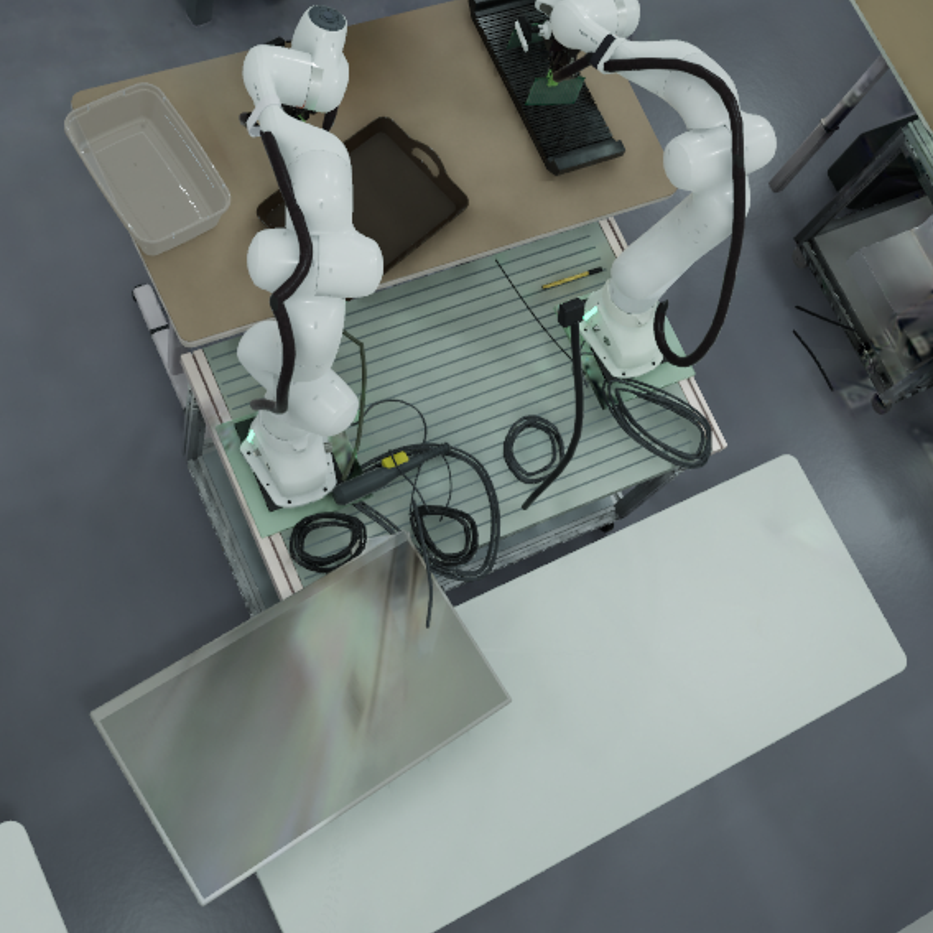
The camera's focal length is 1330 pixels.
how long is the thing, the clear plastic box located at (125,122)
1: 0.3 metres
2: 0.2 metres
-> 1
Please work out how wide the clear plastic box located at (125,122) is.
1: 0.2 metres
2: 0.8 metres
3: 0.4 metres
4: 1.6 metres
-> 1
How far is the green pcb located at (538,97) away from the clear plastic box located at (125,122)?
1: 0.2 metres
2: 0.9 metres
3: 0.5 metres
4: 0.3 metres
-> 2
